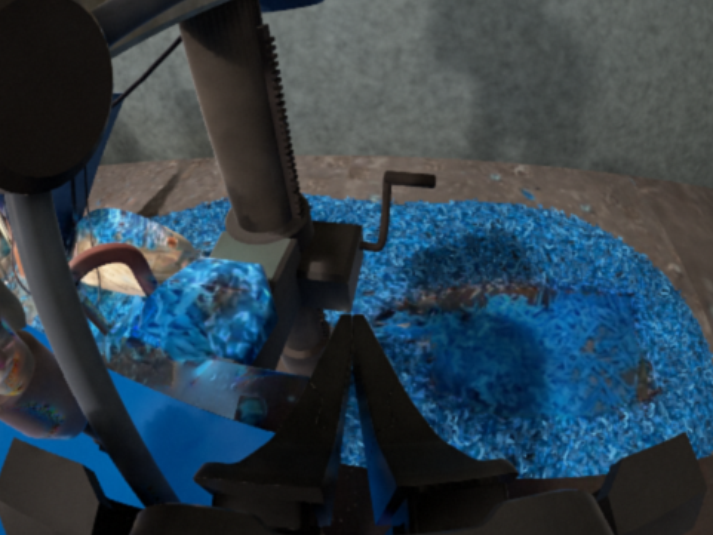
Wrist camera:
Is pixel 166,470 or is pixel 688,28 the farther one from the camera?
[A] pixel 688,28
[B] pixel 166,470
=> A
nearer the camera? pixel 464,62 or pixel 667,188
[A] pixel 667,188
[B] pixel 464,62
=> B
Need depth of pixel 309,54 from the camera.
[A] 85.3 inches
[B] 292.9 inches
[C] 158.1 inches
[D] 46.1 inches
=> D
Depth reading at pixel 435,91?
[A] 22.3 inches
[B] 15.0 inches
[C] 33.0 inches
[D] 49.0 inches
=> D
Does pixel 532,150 lie beyond 30 inches of the camera?
[A] Yes
[B] No
=> A
